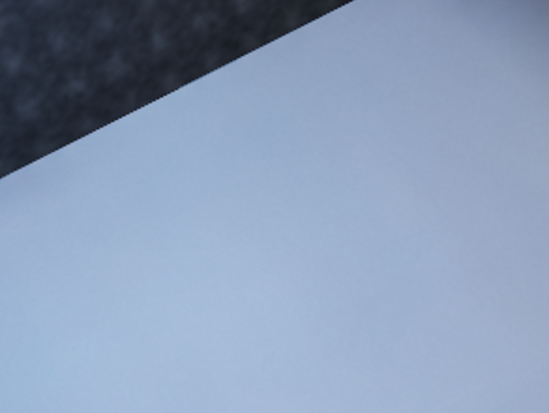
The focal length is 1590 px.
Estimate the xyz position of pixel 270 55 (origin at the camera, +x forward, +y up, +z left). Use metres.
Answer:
(0.844, 0.080, 0.002)

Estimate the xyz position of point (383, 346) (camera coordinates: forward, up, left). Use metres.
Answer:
(0.676, -0.060, -0.046)

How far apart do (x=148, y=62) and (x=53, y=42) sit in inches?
2.28

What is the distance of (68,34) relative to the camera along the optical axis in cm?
79.9

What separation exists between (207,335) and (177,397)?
0.036m

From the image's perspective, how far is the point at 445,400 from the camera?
25.51 inches

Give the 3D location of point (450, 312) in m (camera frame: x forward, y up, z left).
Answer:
(0.684, -0.046, -0.076)

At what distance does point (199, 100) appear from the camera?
2.711 ft

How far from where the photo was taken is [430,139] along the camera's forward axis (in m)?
0.770

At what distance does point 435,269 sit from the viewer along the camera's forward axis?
705 millimetres

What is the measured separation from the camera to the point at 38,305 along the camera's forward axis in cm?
73.5

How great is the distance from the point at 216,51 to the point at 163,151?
79mm

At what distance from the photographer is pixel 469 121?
775 mm

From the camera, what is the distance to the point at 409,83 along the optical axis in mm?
805

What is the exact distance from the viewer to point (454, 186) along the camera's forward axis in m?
0.742
